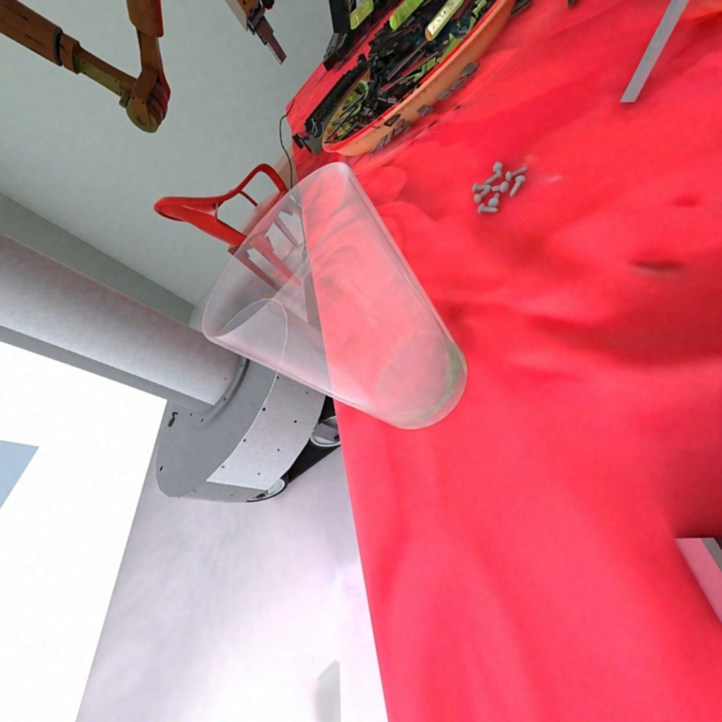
Is the clear plastic cup at (383, 357) nearer to the point the photo was taken from than the pale yellow-green bar at (440, 22)? Reply YES or NO.
YES.

Is the distance from the camera to pixel (654, 494) greater than the distance to pixel (497, 140)? Reply YES or NO.
NO.

what's the gap in depth from pixel (181, 473) to pixel (364, 41)
Answer in centimeters. Use a full sentence.
The extra depth of pixel (364, 41) over pixel (181, 473) is 14.7 centimeters.

Depth-wise, which is further back, pixel (642, 163) or pixel (622, 610)? Use a full sentence.
Comparing pixel (642, 163) with pixel (622, 610), the object at greater depth is pixel (642, 163).

Pixel (642, 163) to the pale yellow-green bar at (440, 22), how far (centimeters)? Use a full sentence.
As the crow flies, pixel (642, 163) to the pale yellow-green bar at (440, 22) is 22.3 centimeters.

The rod at (652, 54) is how far from the camera (centimeters)? Use a full sentence.
The distance between the lens and the rod at (652, 54) is 10.8 centimeters.

What depth would a depth sensor at the camera report for pixel (473, 253) (centimeters)? Use a full sentence.
Looking through the camera, pixel (473, 253) is about 13.7 centimeters away.

